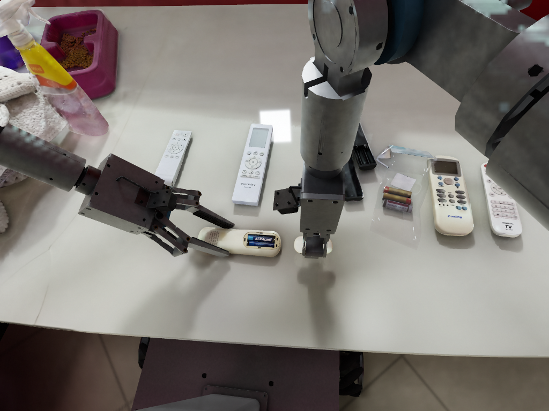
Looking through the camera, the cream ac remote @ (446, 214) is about 531 millimeters away.
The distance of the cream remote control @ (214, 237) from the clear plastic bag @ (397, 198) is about 330 millimeters.
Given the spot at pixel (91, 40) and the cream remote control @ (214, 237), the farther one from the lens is the spot at pixel (91, 40).
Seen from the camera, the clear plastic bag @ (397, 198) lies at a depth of 560 millimeters.
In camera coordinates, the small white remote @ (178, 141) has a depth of 660 millimeters.
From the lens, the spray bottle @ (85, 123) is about 657 millimeters away.
